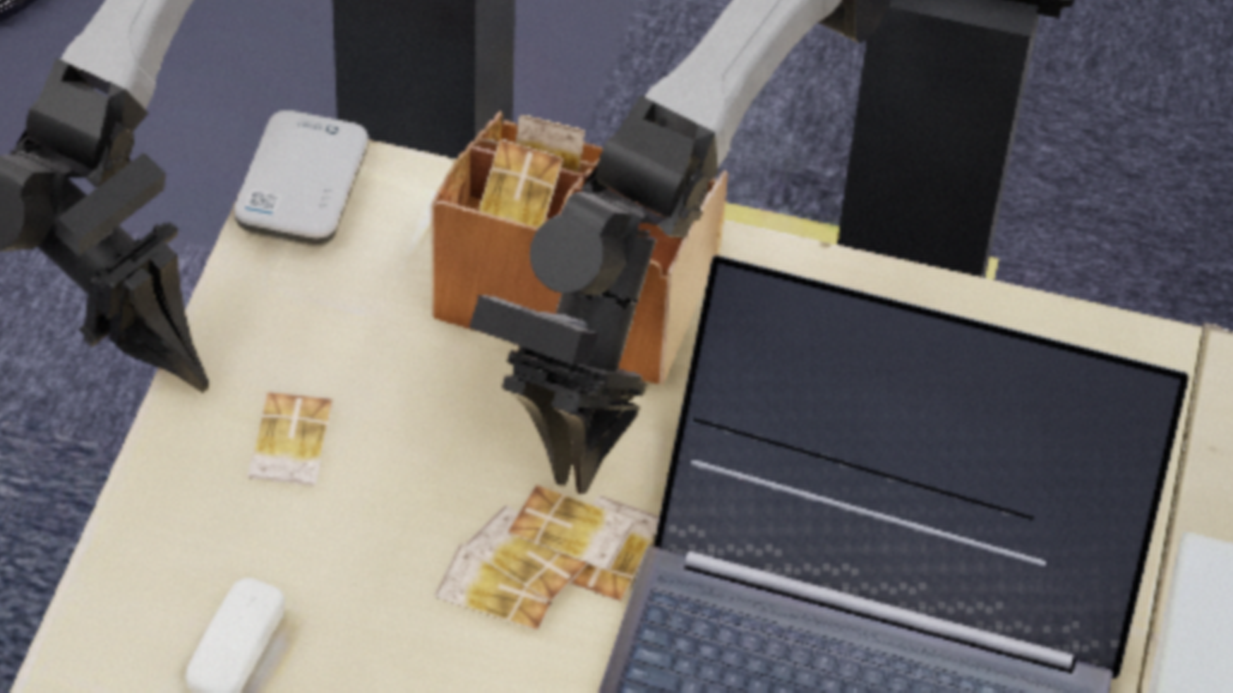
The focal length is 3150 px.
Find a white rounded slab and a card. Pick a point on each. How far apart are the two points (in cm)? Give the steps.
White rounded slab: at (305, 200), depth ≈ 259.5 cm
Card: at (492, 598), depth ≈ 237.3 cm
Gap in the image plane ≈ 34.1 cm
Depth gap = 259.5 - 237.3 = 22.2 cm
Total distance = √(gap in the image plane² + depth gap²) = √(34.1² + 22.2²) = 40.7 cm
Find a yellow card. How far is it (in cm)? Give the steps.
Position in the image: (574, 538)
Edges: (520, 507), (623, 546)
Span in the image = √((623 - 520)² + (546 - 507)²) = 110 px
Real span ≈ 8.6 cm
Distance from the camera = focal length × real span / span in the image = 3150 × 8.6 / 110 = 246.3 cm
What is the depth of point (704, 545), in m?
2.382
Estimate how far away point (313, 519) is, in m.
2.423
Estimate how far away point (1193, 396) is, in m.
2.505
